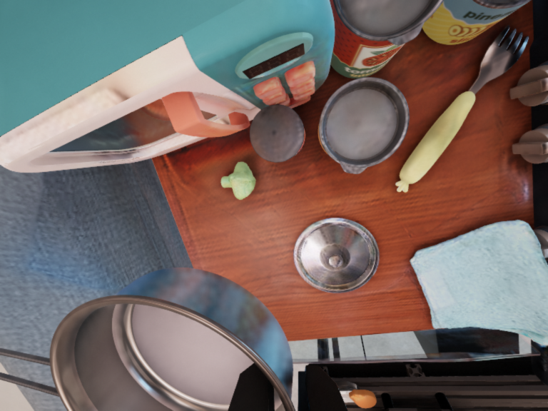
Estimate how far from the lens the light blue folded towel at x=509, y=271 is.
21.1 cm or so.
How far is the light blue folded towel at x=509, y=271 to the silver pot lid at x=335, y=267?
They're about 16.4 cm apart.
Can you tell me which is farther away, the silver pot lid at x=335, y=267 or point x=322, y=139?
It would be the silver pot lid at x=335, y=267.
Which one is more in the foreground, point x=302, y=128 or point x=49, y=197?
Closer: point x=302, y=128
Distance of point x=447, y=252 from the lens?
About 23.0 cm.
Give the 3D distance separating point x=322, y=139 and point x=447, y=252.
They're about 18.6 cm apart.
Pick the farther one: point x=0, y=173 or point x=242, y=343.
Point x=0, y=173 is deeper.
